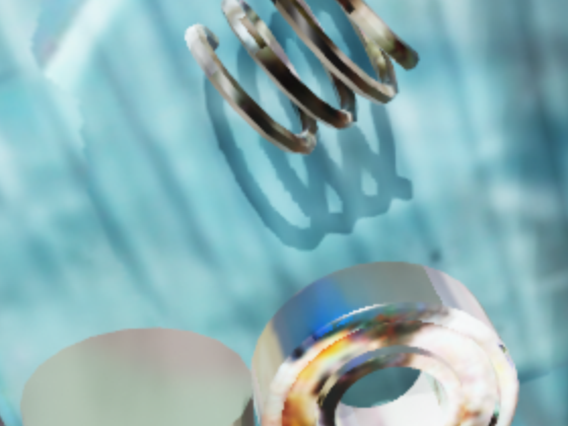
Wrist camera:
Query: Distance from camera to pixel 471,416: does it exceed 10 cm?
Result: Yes.
Query: Guess how far pixel 416,214 is from the lens.
Result: Approximately 17.4 cm.
Query: Not the pixel distance, the real one: how far is pixel 416,214 from pixel 471,416?
Result: Approximately 2.8 cm.
Query: What distance is there between pixel 242,242 and pixel 382,149?
Result: Approximately 2.1 cm.
